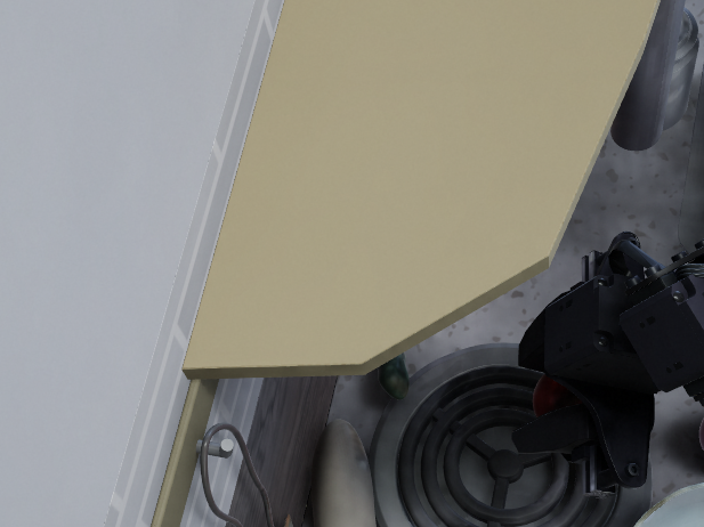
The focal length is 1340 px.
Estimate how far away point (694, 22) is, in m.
0.64
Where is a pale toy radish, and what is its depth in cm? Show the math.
Position in the image: (352, 475)
Edge pixels: (313, 521), (375, 515)
Span in pixels = sqrt((375 - 313)^2 + (521 - 515)^2) = 62 px
Real span ≈ 2.9 cm
Depth = focal length * real span / span in pixels = 1340 * 2.9 / 62 = 62.7 cm
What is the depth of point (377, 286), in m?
0.43
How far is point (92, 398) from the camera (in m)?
0.37
